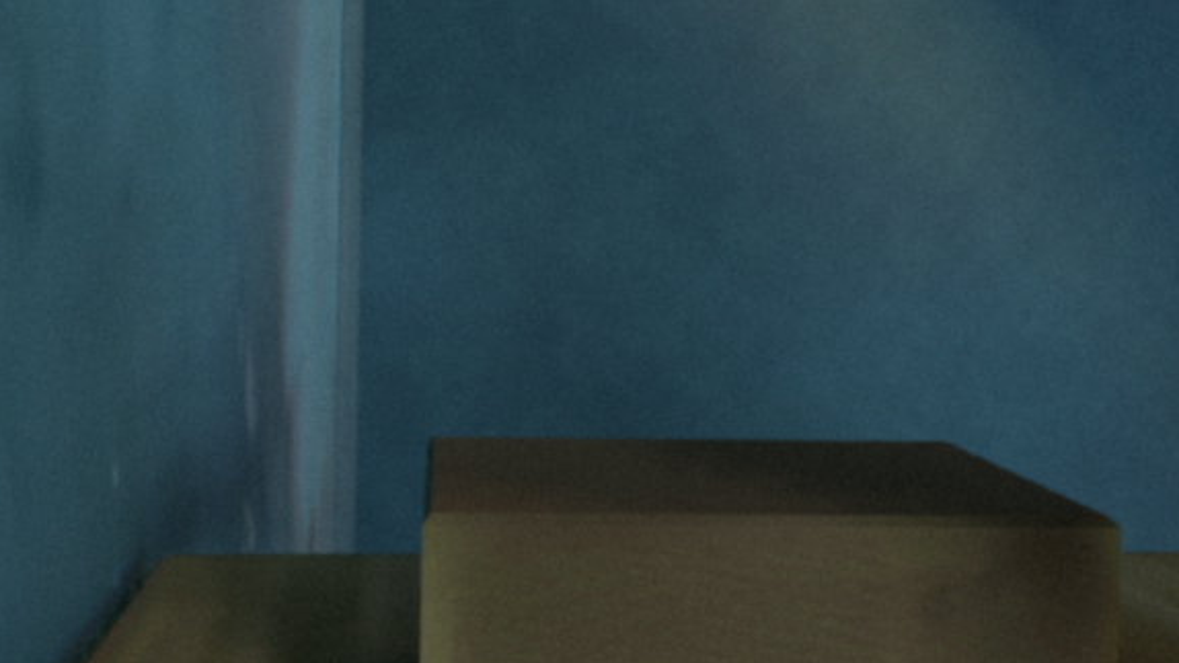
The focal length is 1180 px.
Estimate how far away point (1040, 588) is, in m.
0.250
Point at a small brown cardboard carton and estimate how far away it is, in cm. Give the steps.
Position in the image: (867, 573)
Opposite edges: (421, 598), (1118, 598)
Size in the image = 1118 - 421 = 697 px
True size ≈ 14.8 cm
Depth = focal length * true size / size in the image = 1180 * 14.8 / 697 = 25.1 cm
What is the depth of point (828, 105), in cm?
197.3
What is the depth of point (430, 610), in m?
0.243
